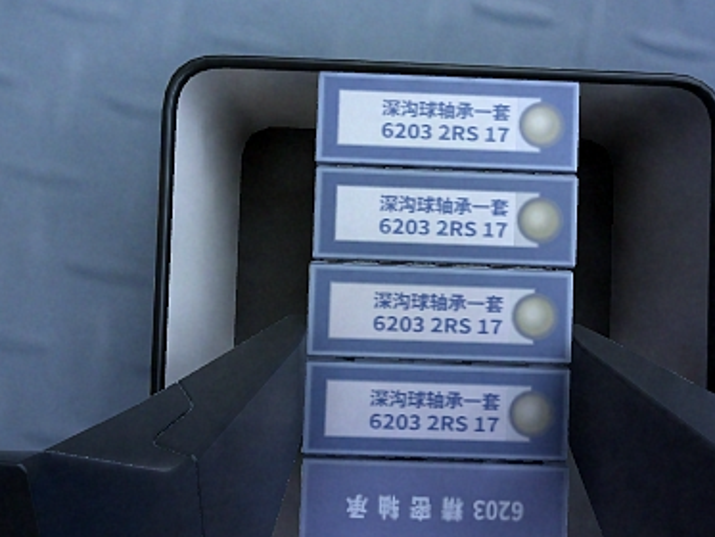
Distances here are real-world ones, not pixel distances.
The distance of the spot at pixel (482, 321) from the spot at pixel (549, 455) is about 1.0 inches.
The scene depth at the spot at pixel (485, 196) is 3.9 inches.
Along the camera's viewing axis, the spot at pixel (386, 528) is 3.9 inches out.
By my estimate, the spot at pixel (415, 367) is 3.9 inches from the camera.
The segment joining the spot at pixel (415, 367) and the spot at pixel (386, 528) has a length of 1.1 inches.
The distance from the spot at pixel (485, 196) to the spot at pixel (708, 64) is 3.6 inches.
Ranking the spot at pixel (355, 165) and the spot at pixel (708, 64) by depth, the farther comes out as the spot at pixel (708, 64).
